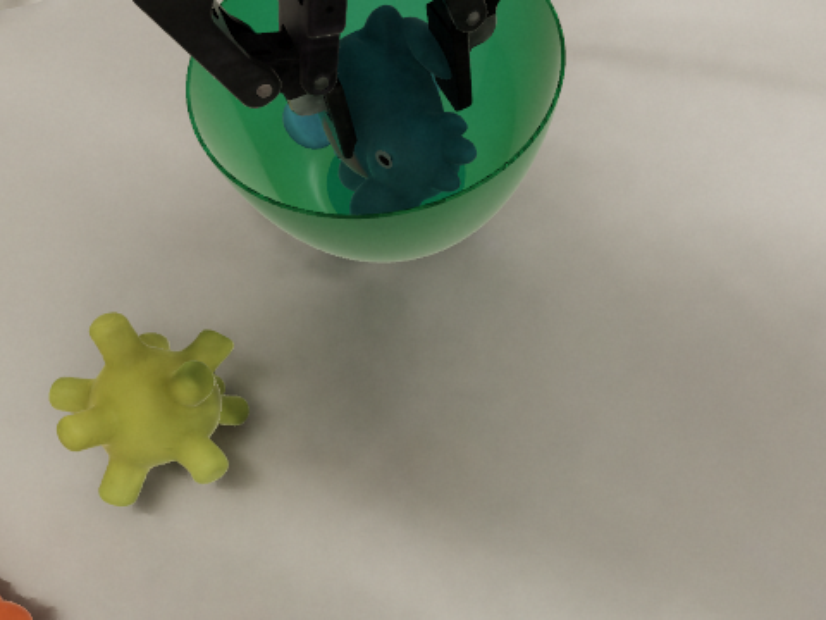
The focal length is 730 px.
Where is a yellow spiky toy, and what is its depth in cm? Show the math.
Position in the image: (172, 395)
Opposite edges: (56, 424), (223, 383)
Size in the image = √((223 - 56)² + (424 - 383)²) = 172 px
True size ≈ 6.2 cm
Distance from the camera = focal length · true size / size in the image = 730 · 6.2 / 172 = 26.3 cm
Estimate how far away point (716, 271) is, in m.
0.328
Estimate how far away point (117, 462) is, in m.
0.276
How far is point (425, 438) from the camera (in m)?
0.307
